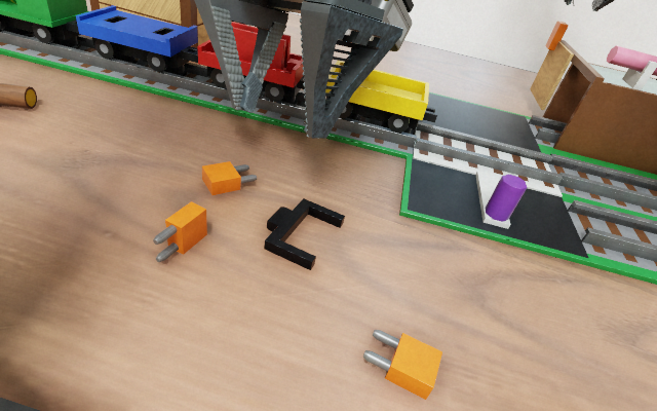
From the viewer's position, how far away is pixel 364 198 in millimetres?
320

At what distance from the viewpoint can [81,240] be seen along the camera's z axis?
0.238 metres

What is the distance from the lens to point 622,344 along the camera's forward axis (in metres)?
0.246

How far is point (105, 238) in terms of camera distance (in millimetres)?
242

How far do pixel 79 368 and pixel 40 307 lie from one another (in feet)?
0.143

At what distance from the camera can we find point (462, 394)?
0.663ft

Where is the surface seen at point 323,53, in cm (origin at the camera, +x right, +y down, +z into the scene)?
(-0.2, -8.0, 21.1)

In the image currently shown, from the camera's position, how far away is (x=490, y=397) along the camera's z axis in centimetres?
20.3

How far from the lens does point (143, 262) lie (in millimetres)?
233

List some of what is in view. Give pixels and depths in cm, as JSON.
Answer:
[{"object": "blue wagon", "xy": [130, 42], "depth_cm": 38.4}, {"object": "orange connector", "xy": [187, 229], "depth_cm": 23.5}, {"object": "log", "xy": [17, 95], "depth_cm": 32.7}, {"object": "pink rod", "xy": [616, 58], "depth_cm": 39.4}, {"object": "black bracket", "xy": [284, 226], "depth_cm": 26.5}]

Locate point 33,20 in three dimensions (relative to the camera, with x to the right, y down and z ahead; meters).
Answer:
(-0.290, -0.182, 0.392)

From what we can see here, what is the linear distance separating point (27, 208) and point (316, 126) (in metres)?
0.189

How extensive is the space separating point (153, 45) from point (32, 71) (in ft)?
0.419

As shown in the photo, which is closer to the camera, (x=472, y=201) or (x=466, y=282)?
(x=466, y=282)

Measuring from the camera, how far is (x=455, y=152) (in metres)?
0.379

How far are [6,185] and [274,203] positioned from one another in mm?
176

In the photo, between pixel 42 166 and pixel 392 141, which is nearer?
pixel 42 166
